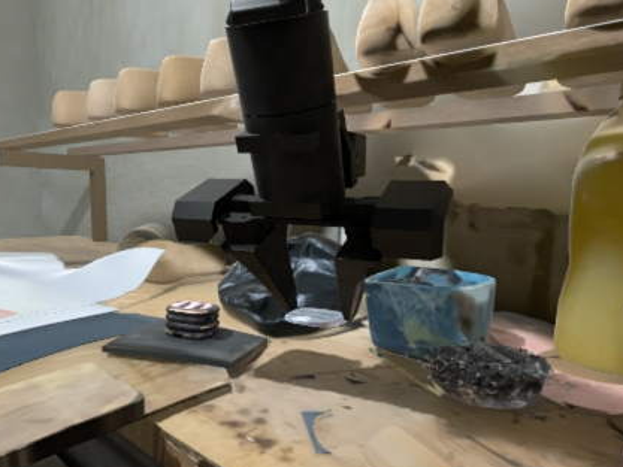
Operator: Tell me how far it is between the spot at (174, 218) and the spot at (197, 188). I need it in millimeters. Leave out the unit.
Robot: 33
Operator: Tell me the distance between the spot at (23, 452) and the yellow bottle at (622, 203). I need it in millimeters. Leave out the unit.
Robot: 450
Operator: Depth of the spot at (174, 218) from the viewer in millimeters? Leave out the unit.
Robot: 308
Operator: Estimate the distance from the camera to the yellow bottle at (622, 203). I need it in millimeters. Leave out the unit.
Robot: 378
Operator: Of the spot at (23, 452) and the spot at (510, 384), which has the smaller depth?
Robot: spot at (23, 452)
Operator: Find which of the spot at (197, 188) and the spot at (66, 445) lies farther from the camera.
Robot: spot at (197, 188)
Operator: In three-dimensional space, how far apart are the spot at (347, 143) and the spot at (493, 23) in millimeters? Leave out the unit.
Robot: 130
